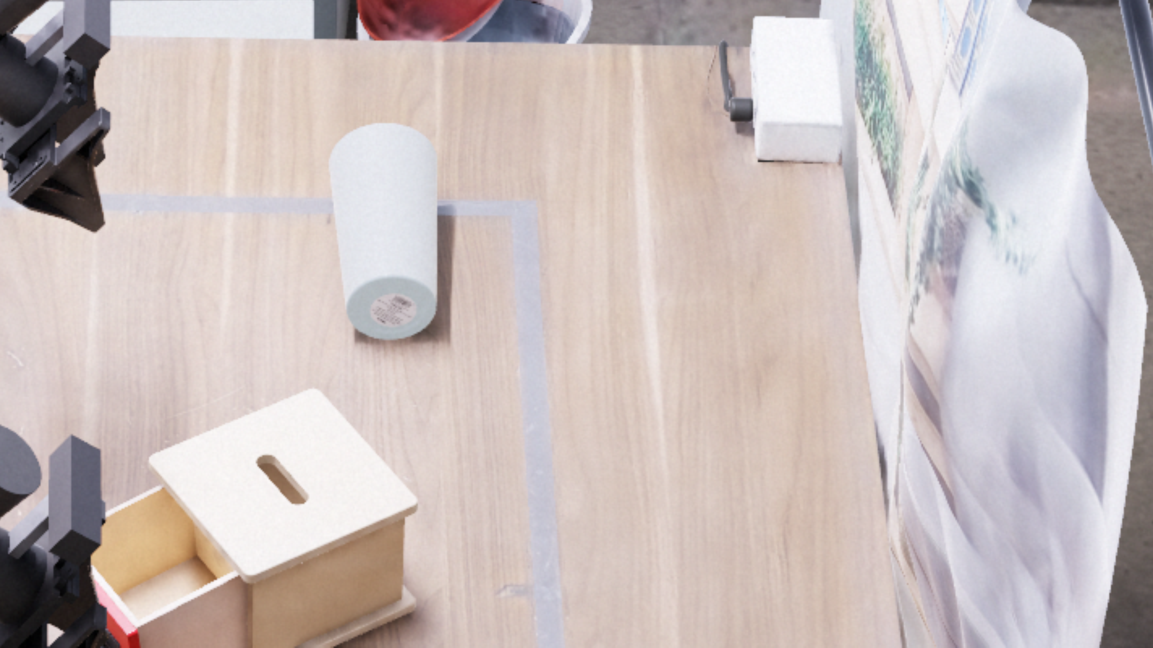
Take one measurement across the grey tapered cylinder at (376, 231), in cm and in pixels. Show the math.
Actual size ≈ 8.1 cm
Endpoints: (337, 231), (437, 231)
Apparent size = 437 - 337 = 100 px
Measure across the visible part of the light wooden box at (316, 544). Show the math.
Actual size ≈ 18.5 cm
Endpoints: (245, 416), (365, 631)
Apparent size = sqrt((365 - 245)^2 + (631 - 416)^2) = 246 px
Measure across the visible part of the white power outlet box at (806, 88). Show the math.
Actual size ≈ 7.4 cm
Endpoints: (753, 92), (840, 87)
Apparent size = sqrt((840 - 753)^2 + (92 - 87)^2) = 87 px
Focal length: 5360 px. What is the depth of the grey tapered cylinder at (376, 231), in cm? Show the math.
Depth = focal length * actual size / apparent size = 5360 * 8.1 / 100 = 434.2 cm
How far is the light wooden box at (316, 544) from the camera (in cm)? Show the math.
Depth = focal length * actual size / apparent size = 5360 * 18.5 / 246 = 403.1 cm
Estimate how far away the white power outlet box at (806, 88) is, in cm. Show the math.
Depth = focal length * actual size / apparent size = 5360 * 7.4 / 87 = 455.9 cm
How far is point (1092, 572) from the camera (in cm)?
321.7
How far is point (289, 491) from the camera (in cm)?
411.8
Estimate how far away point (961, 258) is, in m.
3.454
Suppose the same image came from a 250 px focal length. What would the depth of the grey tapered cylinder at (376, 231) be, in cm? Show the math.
Depth = focal length * actual size / apparent size = 250 * 8.1 / 100 = 20.2 cm
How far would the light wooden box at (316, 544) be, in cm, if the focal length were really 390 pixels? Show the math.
Depth = focal length * actual size / apparent size = 390 * 18.5 / 246 = 29.3 cm
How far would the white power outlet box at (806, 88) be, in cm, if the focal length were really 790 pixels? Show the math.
Depth = focal length * actual size / apparent size = 790 * 7.4 / 87 = 67.2 cm
